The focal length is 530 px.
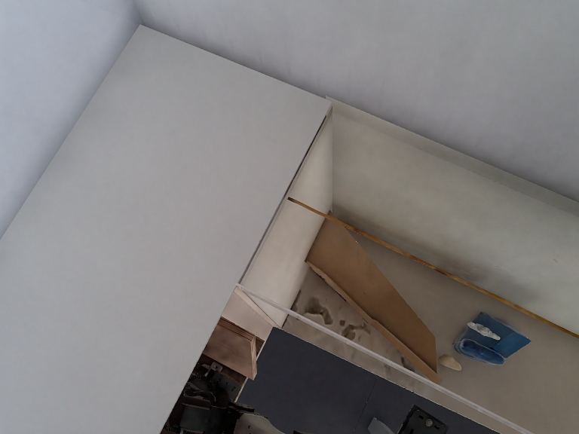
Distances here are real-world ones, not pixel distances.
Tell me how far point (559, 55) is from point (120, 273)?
544 millimetres

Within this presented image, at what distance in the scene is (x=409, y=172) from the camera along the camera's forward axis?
2.671 ft

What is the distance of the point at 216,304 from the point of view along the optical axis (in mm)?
660

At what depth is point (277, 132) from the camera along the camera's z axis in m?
0.722

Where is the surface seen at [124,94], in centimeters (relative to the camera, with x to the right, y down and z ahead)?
(-23.5, -17.4, 75.8)

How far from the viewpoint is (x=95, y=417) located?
0.633 metres

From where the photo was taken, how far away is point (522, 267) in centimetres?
94.4

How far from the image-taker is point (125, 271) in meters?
0.682

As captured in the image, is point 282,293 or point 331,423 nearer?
point 282,293

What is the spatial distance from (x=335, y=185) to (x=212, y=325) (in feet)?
1.521

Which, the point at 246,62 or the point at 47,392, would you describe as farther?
the point at 246,62

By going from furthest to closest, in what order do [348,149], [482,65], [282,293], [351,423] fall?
[351,423] > [282,293] > [348,149] > [482,65]

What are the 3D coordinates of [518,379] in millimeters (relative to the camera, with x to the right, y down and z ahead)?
(490, 348, 1145)

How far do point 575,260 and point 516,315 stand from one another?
0.406 m

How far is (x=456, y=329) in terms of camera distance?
3.885 ft

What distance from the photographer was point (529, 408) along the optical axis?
1.126 m

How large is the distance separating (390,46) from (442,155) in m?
0.201
